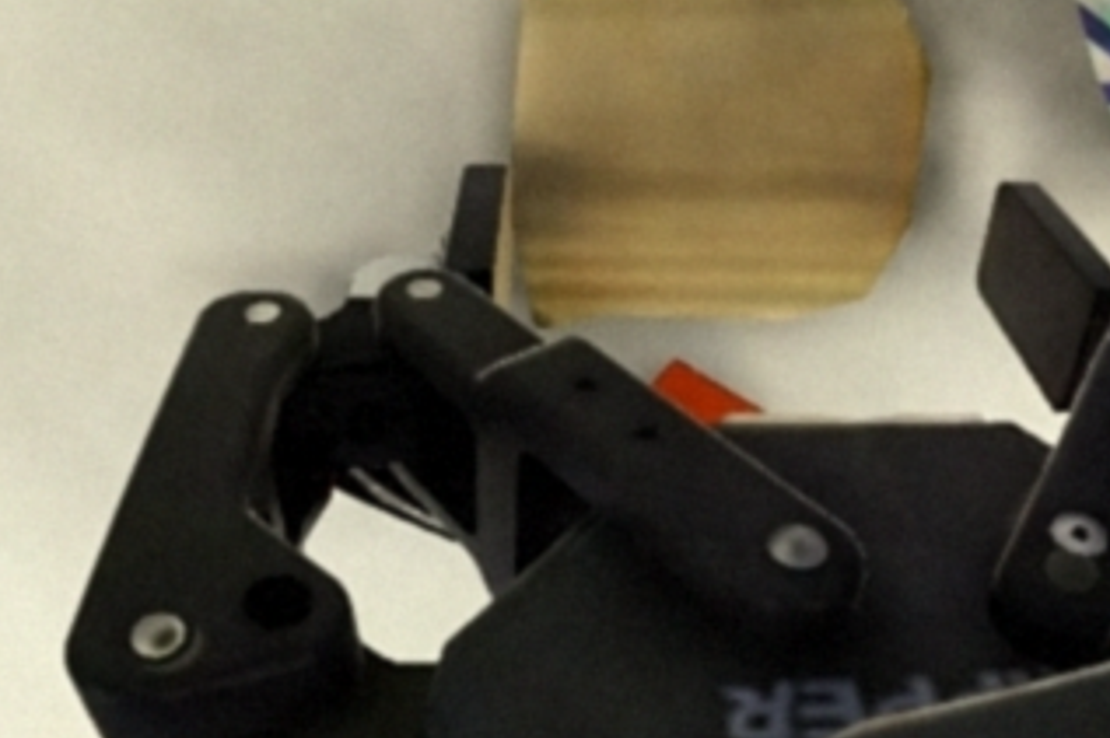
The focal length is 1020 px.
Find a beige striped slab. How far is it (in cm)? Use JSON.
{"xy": [674, 117], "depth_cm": 16.3}
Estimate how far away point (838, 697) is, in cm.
6.9
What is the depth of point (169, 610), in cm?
7.3
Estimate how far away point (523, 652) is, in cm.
7.4
